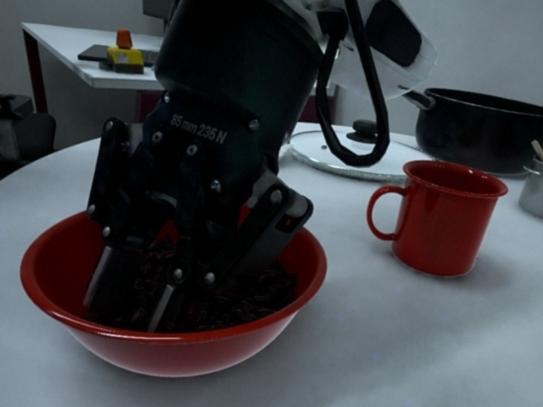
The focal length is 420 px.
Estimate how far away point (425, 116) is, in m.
0.748
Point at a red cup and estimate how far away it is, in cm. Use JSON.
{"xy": [459, 199], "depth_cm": 33.6}
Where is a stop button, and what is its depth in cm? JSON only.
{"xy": [124, 64], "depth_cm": 112.4}
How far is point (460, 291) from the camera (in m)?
0.356
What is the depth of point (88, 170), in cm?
47.9
